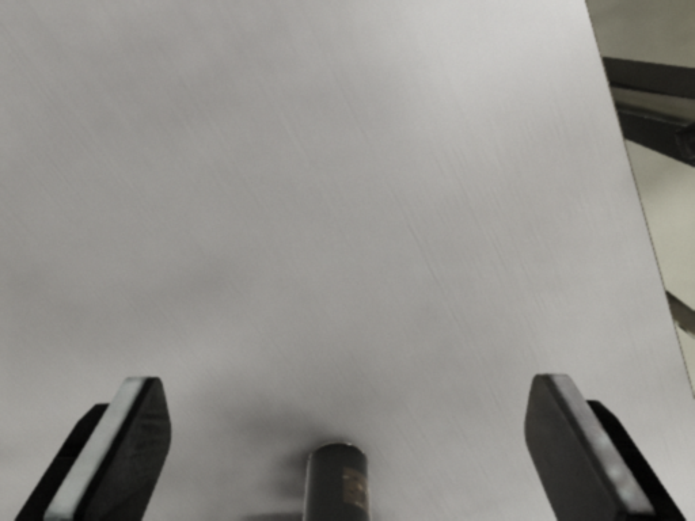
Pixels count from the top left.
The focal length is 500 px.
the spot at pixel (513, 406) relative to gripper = 10 cm to the right, then 14 cm down, then 13 cm forward
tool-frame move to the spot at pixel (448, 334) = 6 cm to the right, then 9 cm down, then 14 cm forward
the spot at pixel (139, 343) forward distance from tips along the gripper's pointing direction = 14 cm
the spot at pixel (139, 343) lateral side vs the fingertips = left
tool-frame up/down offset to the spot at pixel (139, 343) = 10 cm down
